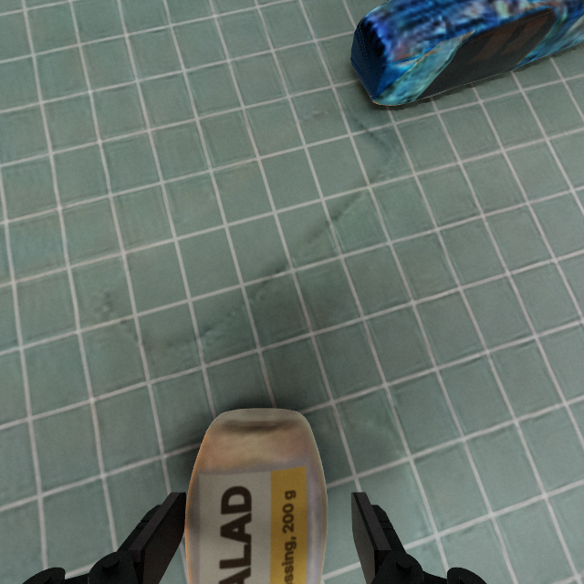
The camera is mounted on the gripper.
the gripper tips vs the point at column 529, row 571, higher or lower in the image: Higher
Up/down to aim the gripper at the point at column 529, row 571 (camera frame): Down
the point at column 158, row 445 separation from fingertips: 8.1 cm
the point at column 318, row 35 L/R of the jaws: Right
